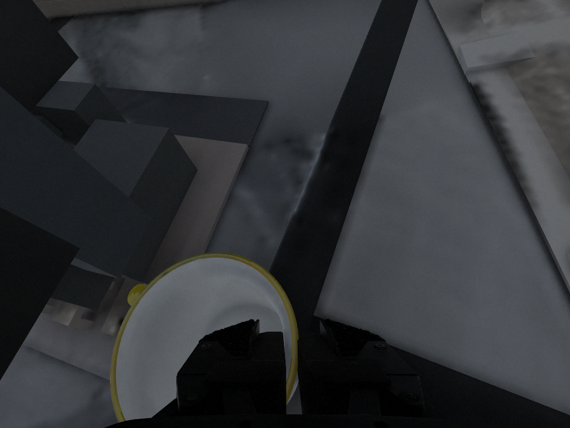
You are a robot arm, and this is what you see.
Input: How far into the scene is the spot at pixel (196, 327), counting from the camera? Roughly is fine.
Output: 24 centimeters
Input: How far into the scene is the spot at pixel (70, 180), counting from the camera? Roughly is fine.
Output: 16 centimeters
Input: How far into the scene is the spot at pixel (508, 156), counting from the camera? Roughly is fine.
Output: 28 centimeters
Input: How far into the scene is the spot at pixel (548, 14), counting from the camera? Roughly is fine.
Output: 34 centimeters
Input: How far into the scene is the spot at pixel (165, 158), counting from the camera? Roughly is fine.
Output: 28 centimeters
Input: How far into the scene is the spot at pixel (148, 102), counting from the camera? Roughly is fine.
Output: 40 centimeters
